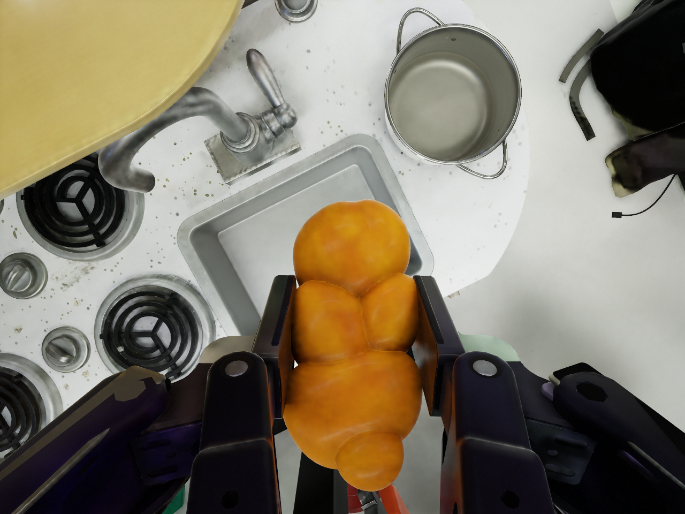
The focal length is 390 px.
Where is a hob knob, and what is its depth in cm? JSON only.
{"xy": [18, 276], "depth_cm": 43.1}
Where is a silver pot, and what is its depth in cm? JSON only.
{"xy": [453, 121], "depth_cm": 43.8}
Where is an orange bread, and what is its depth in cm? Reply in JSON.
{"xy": [335, 297], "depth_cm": 11.0}
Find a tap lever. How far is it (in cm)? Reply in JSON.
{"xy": [266, 80], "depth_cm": 37.6}
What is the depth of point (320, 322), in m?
0.106
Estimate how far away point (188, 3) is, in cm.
19.1
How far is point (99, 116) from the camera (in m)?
0.196
